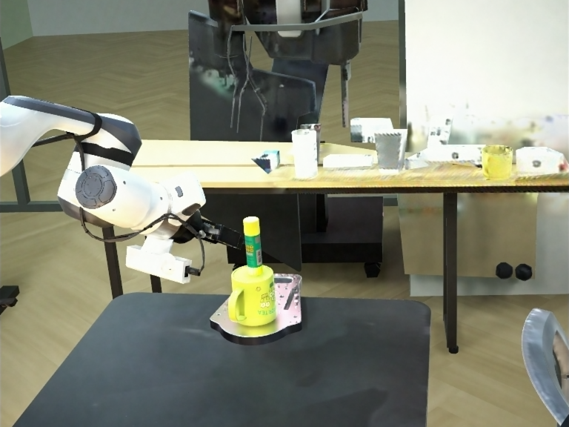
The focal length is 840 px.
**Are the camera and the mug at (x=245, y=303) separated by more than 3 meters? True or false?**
False.

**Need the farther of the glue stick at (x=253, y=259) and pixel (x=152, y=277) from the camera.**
Pixel (x=152, y=277).

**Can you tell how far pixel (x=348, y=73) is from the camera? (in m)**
3.14 meters.

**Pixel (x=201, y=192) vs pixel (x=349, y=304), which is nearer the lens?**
Pixel (x=201, y=192).

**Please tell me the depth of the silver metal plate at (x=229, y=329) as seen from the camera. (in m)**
1.66 meters.

